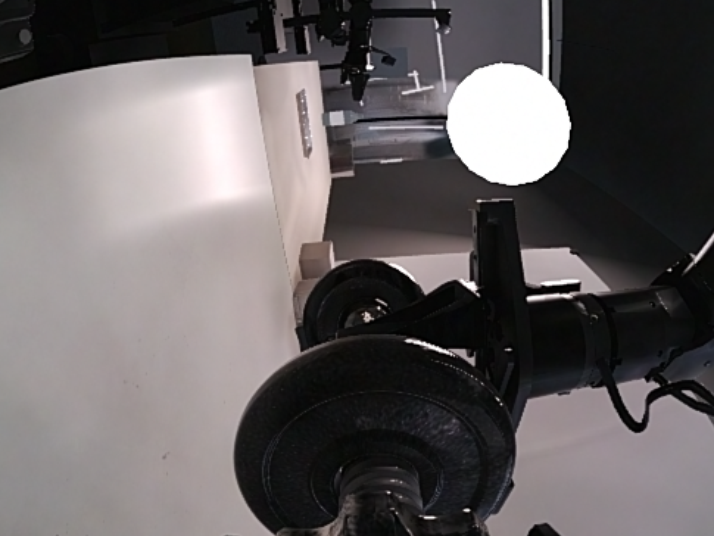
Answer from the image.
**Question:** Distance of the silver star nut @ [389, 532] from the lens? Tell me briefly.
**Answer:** About 6.2 centimeters from the camera.

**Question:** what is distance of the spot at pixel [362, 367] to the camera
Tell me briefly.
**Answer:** Around 9.7 centimeters.

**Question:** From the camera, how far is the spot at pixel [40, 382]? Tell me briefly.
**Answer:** Estimated at 15.4 centimeters.

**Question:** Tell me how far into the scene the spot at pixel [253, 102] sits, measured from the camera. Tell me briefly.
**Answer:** Looks like 64.6 centimeters.

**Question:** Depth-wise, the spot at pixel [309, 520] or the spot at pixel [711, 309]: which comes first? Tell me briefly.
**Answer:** Pretty sure it's the spot at pixel [309, 520].

